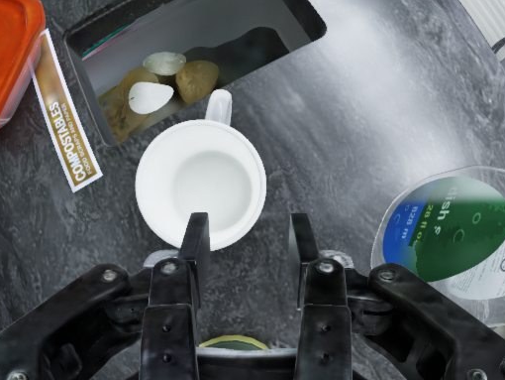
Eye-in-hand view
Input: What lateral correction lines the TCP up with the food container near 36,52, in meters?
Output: 0.194 m left.
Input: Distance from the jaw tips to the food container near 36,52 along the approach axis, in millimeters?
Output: 143 mm.
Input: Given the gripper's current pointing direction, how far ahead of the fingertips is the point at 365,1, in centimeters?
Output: 21.9 cm.
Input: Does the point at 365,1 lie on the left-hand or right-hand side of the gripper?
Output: Right.
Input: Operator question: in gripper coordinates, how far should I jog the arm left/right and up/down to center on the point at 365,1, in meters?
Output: 0.121 m right / 0.133 m up.
